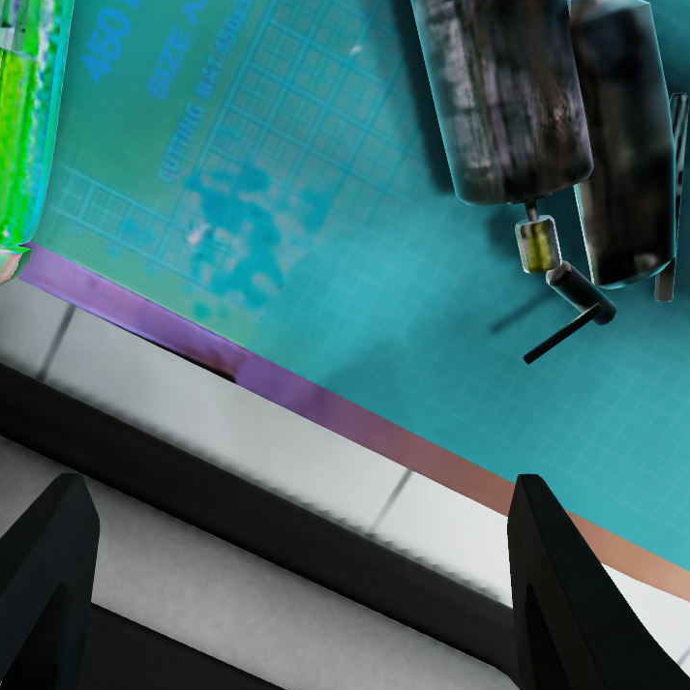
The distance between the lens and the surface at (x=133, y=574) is 50 cm.
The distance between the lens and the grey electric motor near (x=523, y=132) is 15 cm.
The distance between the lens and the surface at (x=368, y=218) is 19 cm.
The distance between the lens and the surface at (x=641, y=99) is 15 cm.
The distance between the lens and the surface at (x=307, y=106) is 18 cm.
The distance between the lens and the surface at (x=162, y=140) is 18 cm.
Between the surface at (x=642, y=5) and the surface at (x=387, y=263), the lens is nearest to the surface at (x=642, y=5).
